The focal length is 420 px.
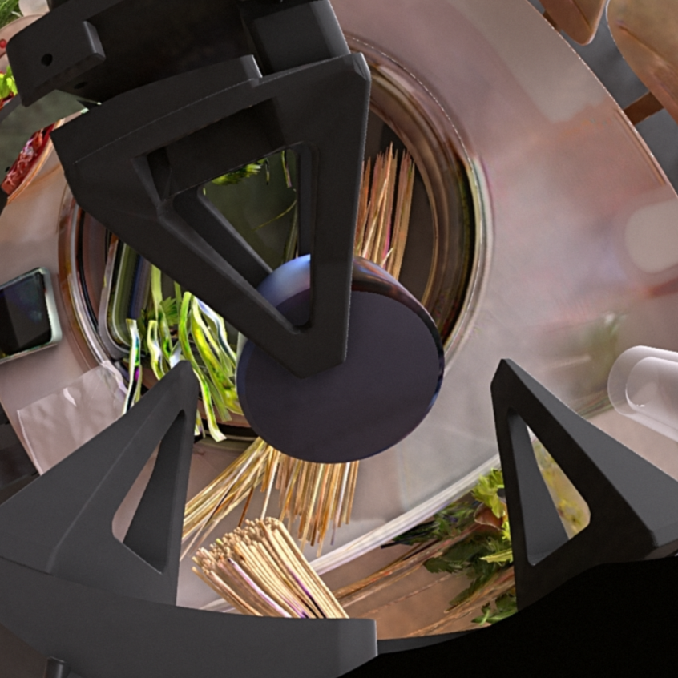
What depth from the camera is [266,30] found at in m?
0.070

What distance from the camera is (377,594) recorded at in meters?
0.330

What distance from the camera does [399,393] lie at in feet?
0.423

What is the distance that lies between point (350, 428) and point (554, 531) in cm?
7.1

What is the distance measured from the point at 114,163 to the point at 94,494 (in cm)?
6.4

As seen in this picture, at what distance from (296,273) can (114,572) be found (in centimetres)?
9.4

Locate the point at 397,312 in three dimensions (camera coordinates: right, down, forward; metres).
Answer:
(0.016, -0.007, 0.117)

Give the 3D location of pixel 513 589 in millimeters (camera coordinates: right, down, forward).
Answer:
(152, 223, 308)

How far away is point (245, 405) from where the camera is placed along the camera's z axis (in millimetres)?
122

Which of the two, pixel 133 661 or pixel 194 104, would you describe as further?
pixel 194 104

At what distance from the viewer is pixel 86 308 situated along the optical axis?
0.355 m

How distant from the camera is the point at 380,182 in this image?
35.2 cm

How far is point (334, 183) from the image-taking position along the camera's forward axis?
0.086m

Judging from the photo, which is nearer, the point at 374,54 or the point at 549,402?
the point at 549,402

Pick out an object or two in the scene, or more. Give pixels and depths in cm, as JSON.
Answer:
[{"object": "black phone", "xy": [23, 322], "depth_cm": 34.4}]

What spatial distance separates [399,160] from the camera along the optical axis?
14.47 inches

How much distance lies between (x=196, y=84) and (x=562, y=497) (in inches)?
13.25

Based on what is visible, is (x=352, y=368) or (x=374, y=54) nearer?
(x=352, y=368)
